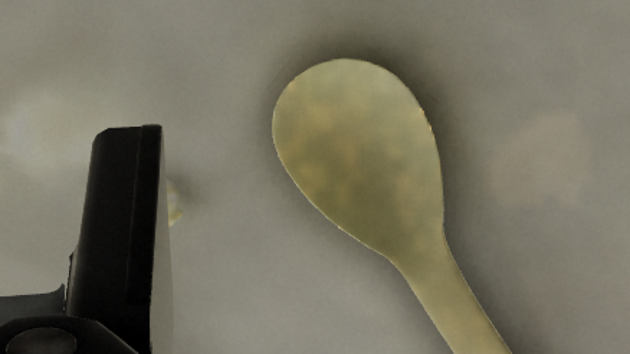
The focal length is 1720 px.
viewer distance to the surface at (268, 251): 417 millimeters
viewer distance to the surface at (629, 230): 407 millimeters
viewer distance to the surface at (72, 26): 406 millimeters
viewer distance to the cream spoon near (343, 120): 401 millimeters
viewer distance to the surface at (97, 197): 144 millimeters
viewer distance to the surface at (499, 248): 412 millimeters
